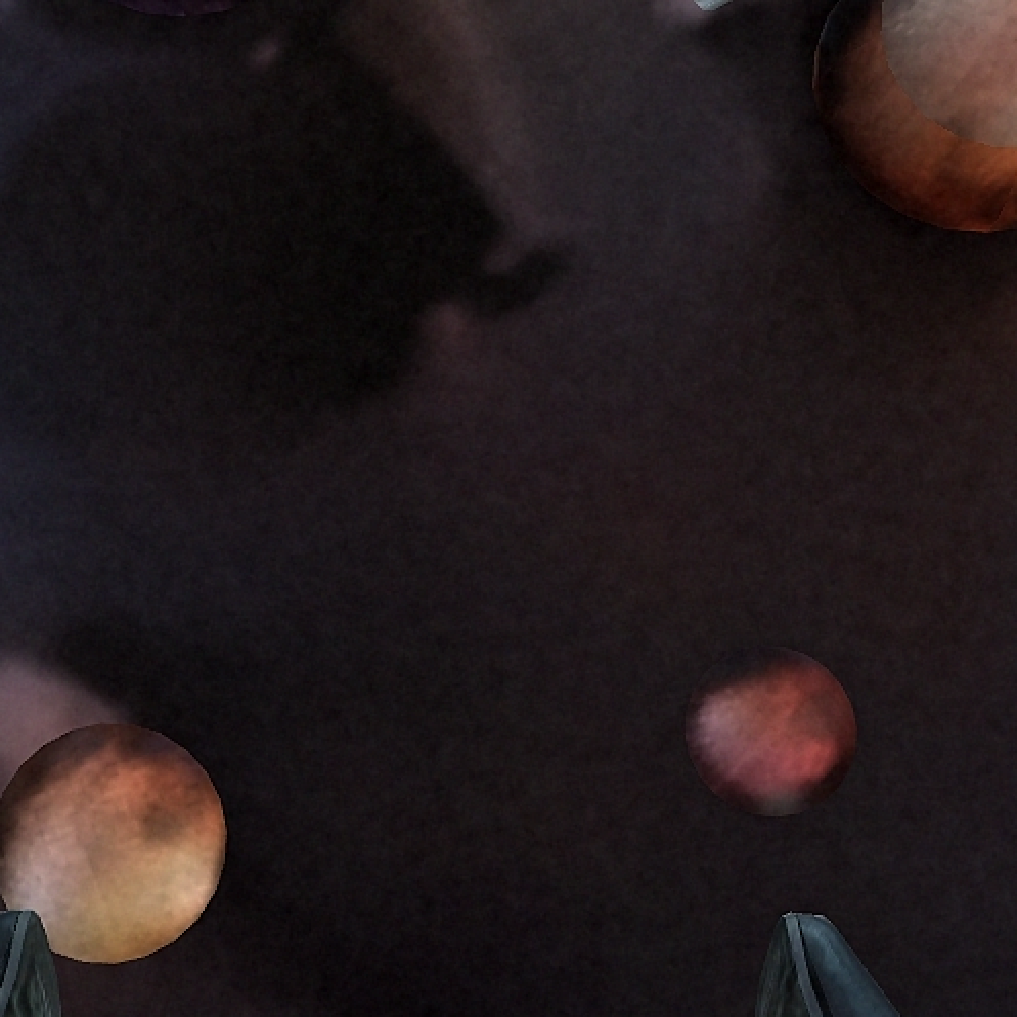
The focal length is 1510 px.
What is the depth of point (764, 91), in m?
0.227
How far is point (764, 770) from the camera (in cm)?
20.7
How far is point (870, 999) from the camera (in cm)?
11.3
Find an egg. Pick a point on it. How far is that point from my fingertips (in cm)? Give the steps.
Where the fingertips would meet: pixel (399, 971), depth ≈ 12.6 cm
Egg: pixel (91, 874), depth ≈ 20.3 cm
Forward = object depth - fingertip depth = 20.3 - 12.6 = 7.7 cm
Right of the fingertips ≈ -4.1 cm
Down from the fingertips ≈ 0.6 cm
Distance = sqrt(forward^2 + right^2 + down^2) = sqrt(7.7^2 + (-4.1)^2 + 0.6^2) = 8.7 cm
